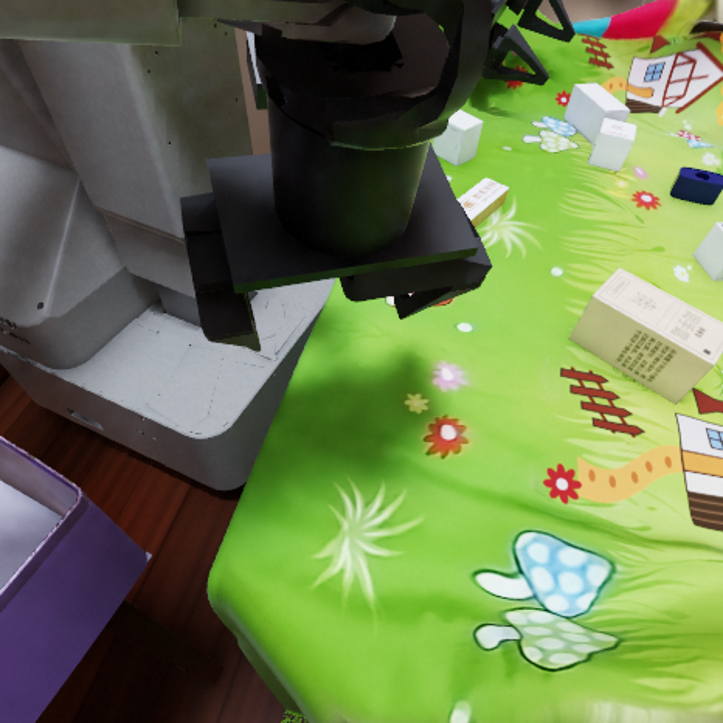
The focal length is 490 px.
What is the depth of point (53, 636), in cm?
30.5
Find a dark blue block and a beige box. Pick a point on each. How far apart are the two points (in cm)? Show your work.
Dark blue block: at (681, 190), depth: about 55.8 cm
Beige box: at (619, 331), depth: about 37.2 cm
Offset across the image: about 23.9 cm
Depth offset = 55.8 - 37.2 = 18.6 cm
Total distance = sqrt(offset across the image^2 + depth offset^2) = sqrt(23.9^2 + 18.6^2) = 30.3 cm
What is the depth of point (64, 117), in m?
0.574
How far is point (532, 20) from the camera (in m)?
0.655
